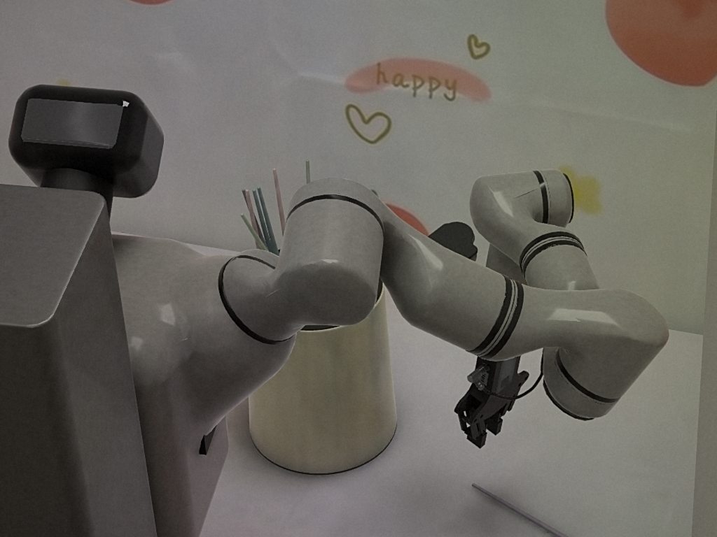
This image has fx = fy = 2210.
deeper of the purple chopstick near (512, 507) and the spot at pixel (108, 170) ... purple chopstick near (512, 507)
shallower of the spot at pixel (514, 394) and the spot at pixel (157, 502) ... spot at pixel (157, 502)
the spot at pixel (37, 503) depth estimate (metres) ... 1.66
